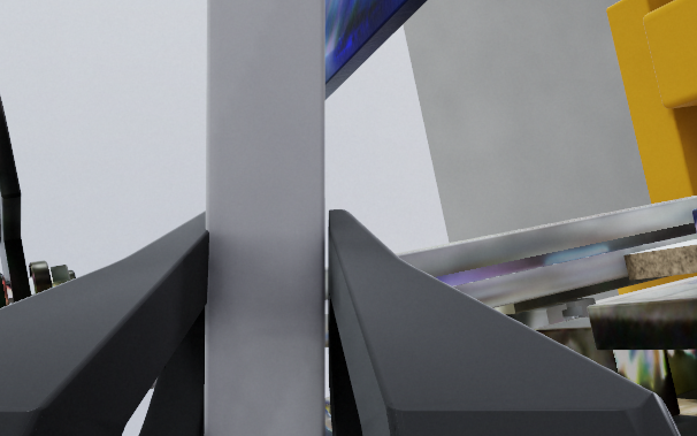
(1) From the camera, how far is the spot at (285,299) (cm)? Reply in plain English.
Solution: The spot at (285,299) is at a depth of 10.9 centimeters.
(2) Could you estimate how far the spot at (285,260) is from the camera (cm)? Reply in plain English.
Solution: By my estimate, the spot at (285,260) is 10.9 centimeters from the camera.
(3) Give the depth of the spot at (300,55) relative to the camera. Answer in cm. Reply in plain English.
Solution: Along the camera's viewing axis, the spot at (300,55) is 11.0 centimeters out.
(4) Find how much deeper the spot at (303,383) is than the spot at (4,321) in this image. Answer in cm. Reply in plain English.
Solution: The front-to-back separation from the spot at (4,321) back to the spot at (303,383) is 3.8 centimeters.
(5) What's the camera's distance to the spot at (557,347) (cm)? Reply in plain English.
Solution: The scene depth at the spot at (557,347) is 6.5 centimeters.
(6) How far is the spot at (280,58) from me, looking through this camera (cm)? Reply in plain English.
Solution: The spot at (280,58) is at a depth of 11.0 centimeters.
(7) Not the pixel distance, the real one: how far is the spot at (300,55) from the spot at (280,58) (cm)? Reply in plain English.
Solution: Measured in 3D, the distance from the spot at (300,55) to the spot at (280,58) is 0.3 centimeters.
